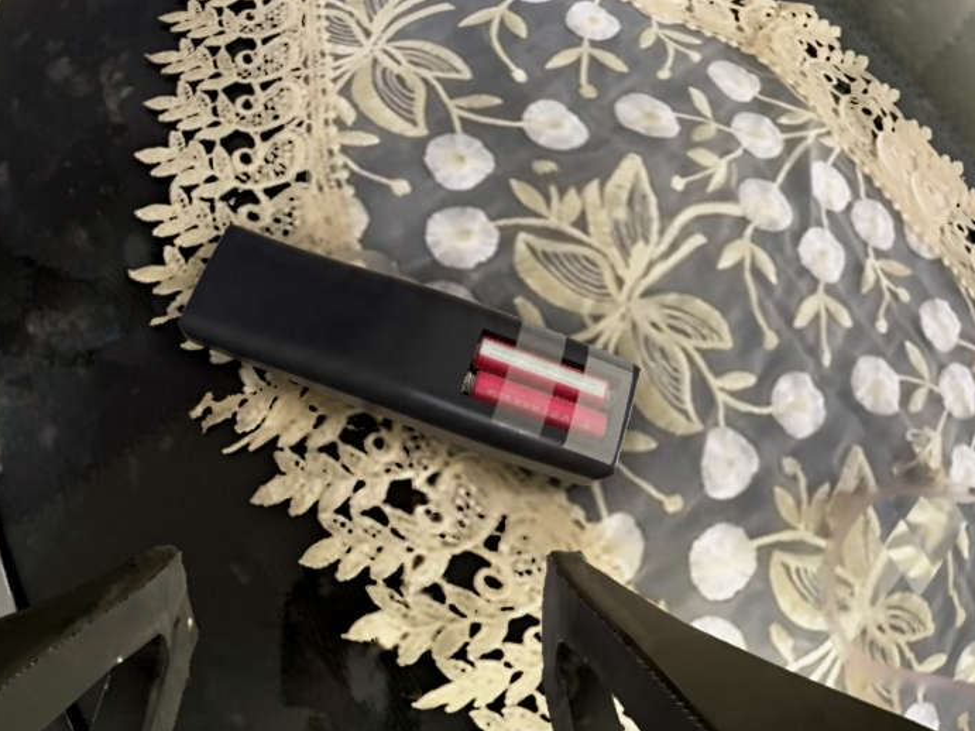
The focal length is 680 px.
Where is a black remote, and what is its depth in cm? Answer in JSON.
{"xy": [237, 297], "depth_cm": 21.8}
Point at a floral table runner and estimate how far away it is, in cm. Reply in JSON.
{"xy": [875, 529], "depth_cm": 20.8}
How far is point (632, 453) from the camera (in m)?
0.22
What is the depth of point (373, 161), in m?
0.26
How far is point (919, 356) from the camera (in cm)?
23.5
